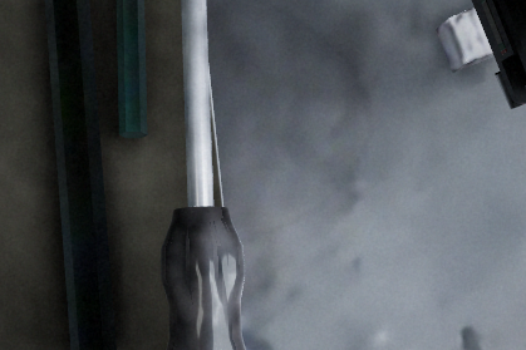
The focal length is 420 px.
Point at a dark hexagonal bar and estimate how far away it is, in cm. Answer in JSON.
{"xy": [94, 329], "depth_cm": 10.9}
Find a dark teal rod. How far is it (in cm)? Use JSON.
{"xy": [129, 77], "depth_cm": 11.6}
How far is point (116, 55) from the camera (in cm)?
12.3
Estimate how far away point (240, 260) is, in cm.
8.7
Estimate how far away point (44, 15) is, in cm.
12.0
